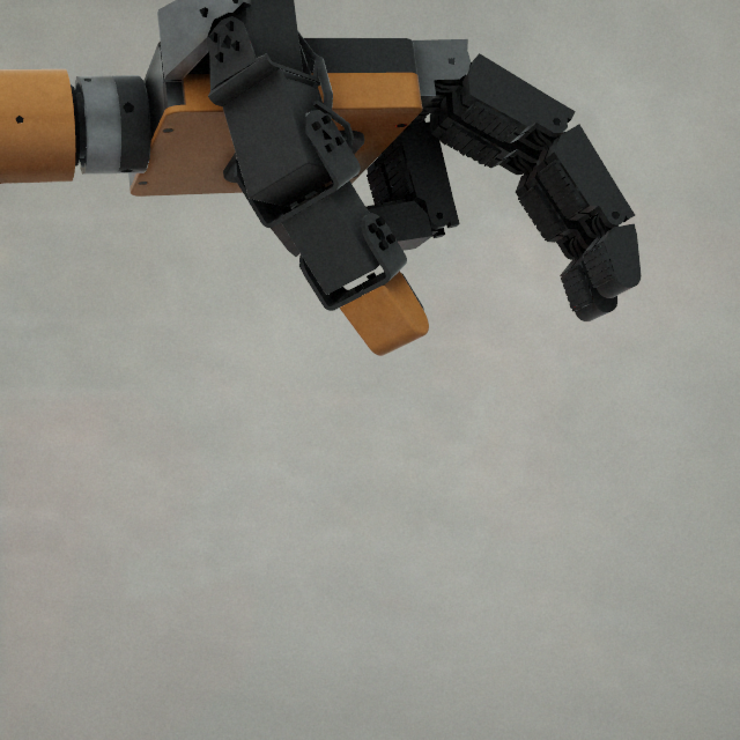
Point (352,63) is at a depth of 60 centimetres.
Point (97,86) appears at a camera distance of 61 centimetres.
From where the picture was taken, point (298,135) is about 53 centimetres away.
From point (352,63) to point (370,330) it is 13 centimetres.
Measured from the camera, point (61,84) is 60 centimetres away.
